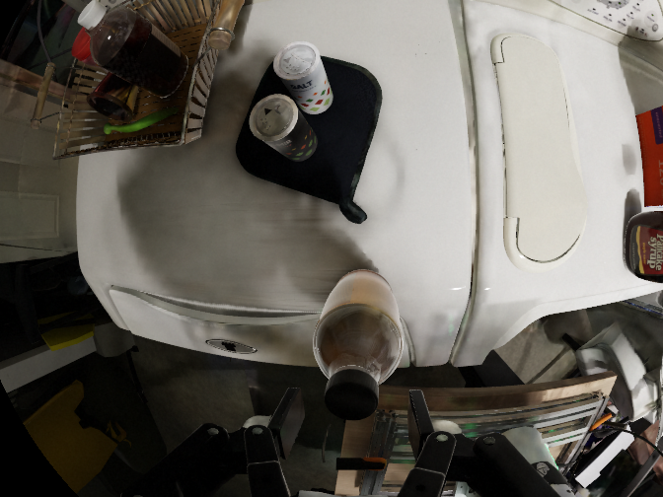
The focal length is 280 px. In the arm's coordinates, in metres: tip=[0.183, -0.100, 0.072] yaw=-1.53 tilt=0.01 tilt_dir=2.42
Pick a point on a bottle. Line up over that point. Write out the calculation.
Bottle: at (347, 341)
Going straight down, the gripper lands at: (360, 347)
Error right in the picture ≈ -0.006 m
Error up in the picture ≈ 0.022 m
Picture right, in the arm's axes = (cos(yaw), sin(yaw)) = (cos(-1.53), sin(-1.53)) = (0.041, -0.999)
Picture up, in the arm's axes = (-sin(yaw), cos(yaw)) = (0.999, 0.041)
Move = error right × picture right + error up × picture up = -0.006 × (0.041, -0.999) + 0.022 × (0.999, 0.041) = (0.022, 0.007) m
Target = tip + move = (0.183, -0.100) + (0.022, 0.007) = (0.205, -0.093) m
Length of the move = √(0.022² + 0.007²) = 0.023 m
Lined up to begin with (within 0.02 m)? 0.023 ≥ 0.02, so no
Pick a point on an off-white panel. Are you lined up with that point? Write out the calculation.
Off-white panel: at (542, 183)
Going straight down, the gripper lands at: (360, 347)
Error right in the picture ≈ 0.211 m
Error up in the picture ≈ 0.140 m
Picture right, in the arm's axes = (cos(yaw), sin(yaw)) = (cos(-1.53), sin(-1.53)) = (0.041, -0.999)
Picture up, in the arm's axes = (-sin(yaw), cos(yaw)) = (0.999, 0.041)
Move = error right × picture right + error up × picture up = 0.211 × (0.041, -0.999) + 0.140 × (0.999, 0.041) = (0.149, -0.205) m
Target = tip + move = (0.183, -0.100) + (0.149, -0.205) = (0.332, -0.305) m
Length of the move = √(0.149² + (-0.205)²) = 0.253 m
Lined up (within 0.02 m)? 0.253 ≥ 0.02, so no
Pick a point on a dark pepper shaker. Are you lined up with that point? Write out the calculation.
Dark pepper shaker: at (298, 142)
Going straight down, the gripper lands at: (360, 347)
Error right in the picture ≈ -0.057 m
Error up in the picture ≈ 0.165 m
Picture right, in the arm's axes = (cos(yaw), sin(yaw)) = (cos(-1.53), sin(-1.53)) = (0.041, -0.999)
Picture up, in the arm's axes = (-sin(yaw), cos(yaw)) = (0.999, 0.041)
Move = error right × picture right + error up × picture up = -0.057 × (0.041, -0.999) + 0.165 × (0.999, 0.041) = (0.162, 0.064) m
Target = tip + move = (0.183, -0.100) + (0.162, 0.064) = (0.345, -0.036) m
Length of the move = √(0.162² + 0.064²) = 0.174 m
Lined up (within 0.02 m)? 0.174 ≥ 0.02, so no
